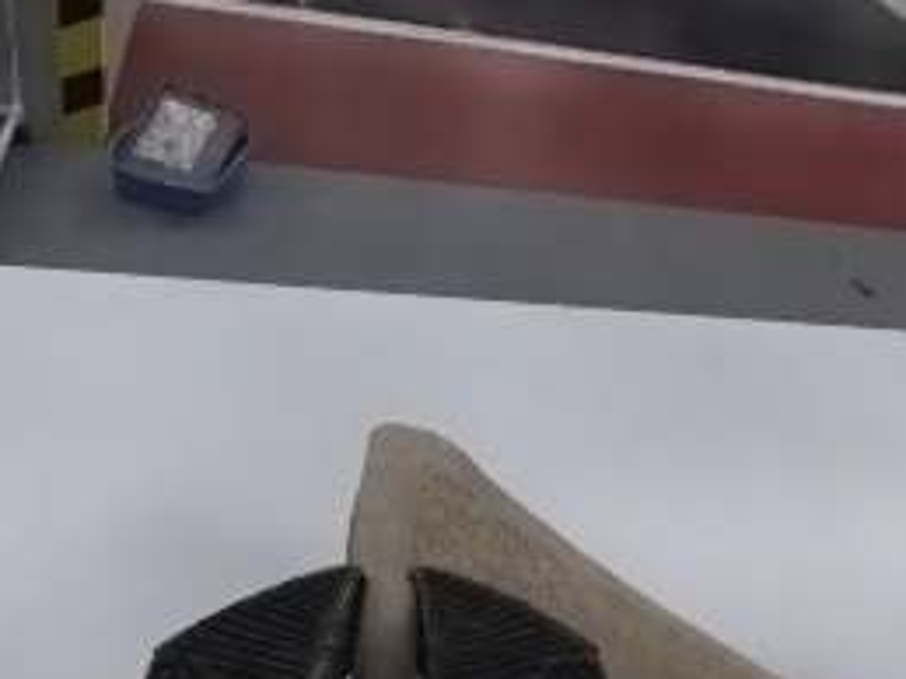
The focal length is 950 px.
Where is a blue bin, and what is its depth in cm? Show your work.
Position in the image: (187, 138)
Edges: (119, 129), (241, 181)
Span in pixels = √((241 - 119)² + (181 - 129)²) = 133 px
Physical span ≈ 25.8 cm
Distance = focal length · physical span / span in pixels = 950 · 25.8 / 133 = 184.3 cm
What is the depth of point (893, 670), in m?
0.352
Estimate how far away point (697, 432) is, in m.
0.434
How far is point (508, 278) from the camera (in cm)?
193.1
